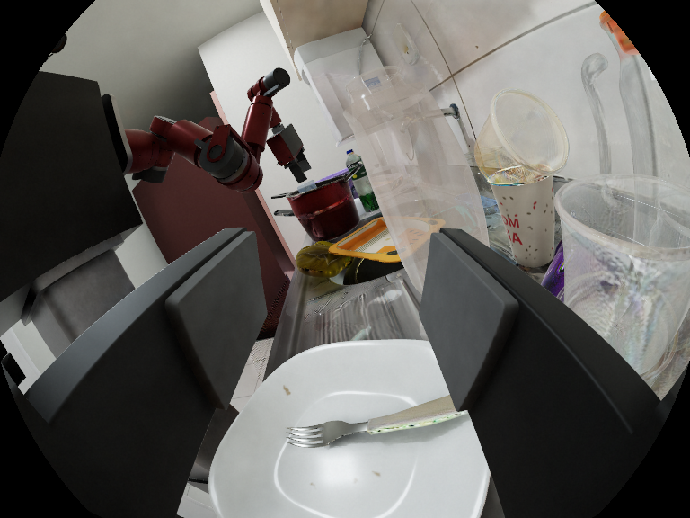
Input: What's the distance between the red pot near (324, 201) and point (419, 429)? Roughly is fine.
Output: 58 centimeters
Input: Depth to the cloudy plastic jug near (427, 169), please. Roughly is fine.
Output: 19 centimeters
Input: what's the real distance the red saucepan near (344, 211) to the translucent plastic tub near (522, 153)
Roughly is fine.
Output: 49 centimeters
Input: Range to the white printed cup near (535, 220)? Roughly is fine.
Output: 22 centimeters
